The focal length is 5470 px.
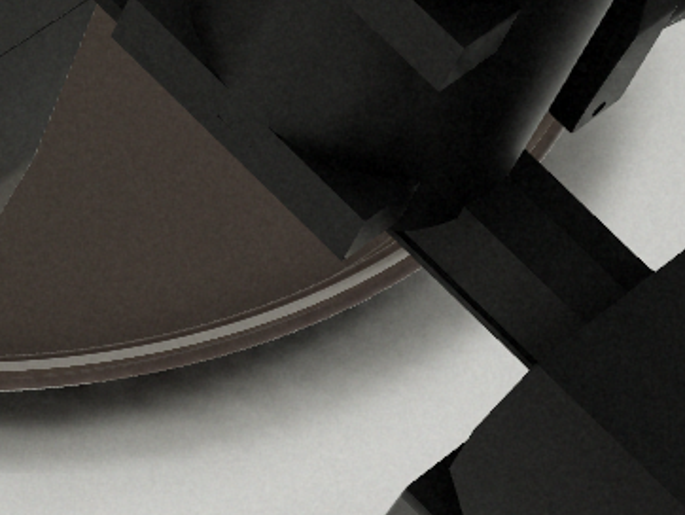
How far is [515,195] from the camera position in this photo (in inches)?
31.58

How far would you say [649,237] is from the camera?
1.152m

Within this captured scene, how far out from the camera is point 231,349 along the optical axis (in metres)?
1.100

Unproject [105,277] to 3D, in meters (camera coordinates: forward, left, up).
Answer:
(1.137, 0.049, -0.004)

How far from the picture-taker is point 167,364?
3.596 ft

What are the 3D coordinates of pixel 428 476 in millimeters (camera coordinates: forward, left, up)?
(799, -13, -32)

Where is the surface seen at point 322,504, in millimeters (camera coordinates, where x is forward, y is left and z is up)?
(1092, 4, -49)

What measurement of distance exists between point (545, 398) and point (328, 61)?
0.057m

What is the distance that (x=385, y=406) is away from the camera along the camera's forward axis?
1.113 metres

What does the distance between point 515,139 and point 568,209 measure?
28mm

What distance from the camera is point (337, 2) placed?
0.759 m

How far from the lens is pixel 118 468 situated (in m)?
1.099

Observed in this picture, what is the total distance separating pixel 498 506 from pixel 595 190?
0.384m

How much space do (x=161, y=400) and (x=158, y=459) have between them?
17 millimetres

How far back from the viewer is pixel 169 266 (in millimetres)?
1139

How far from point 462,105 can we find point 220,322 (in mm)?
336

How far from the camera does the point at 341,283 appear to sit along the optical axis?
3.646ft
